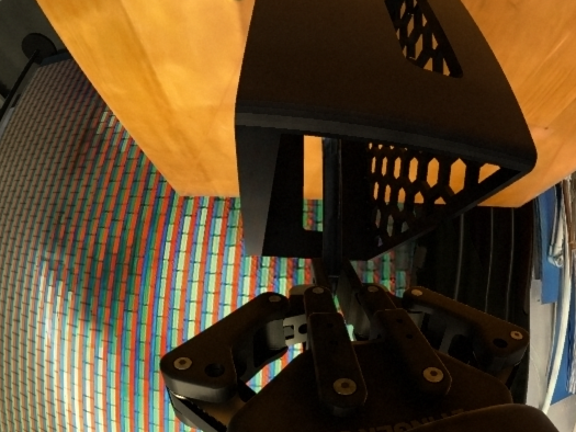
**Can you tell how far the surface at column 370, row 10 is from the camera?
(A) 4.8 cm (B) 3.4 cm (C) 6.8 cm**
(C)

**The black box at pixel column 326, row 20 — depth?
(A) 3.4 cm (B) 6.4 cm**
(B)

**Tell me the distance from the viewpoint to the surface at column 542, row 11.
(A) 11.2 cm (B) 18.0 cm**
(A)

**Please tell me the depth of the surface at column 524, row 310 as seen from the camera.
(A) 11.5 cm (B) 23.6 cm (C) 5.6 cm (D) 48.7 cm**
(D)

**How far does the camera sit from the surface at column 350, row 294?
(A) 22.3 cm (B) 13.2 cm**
(B)

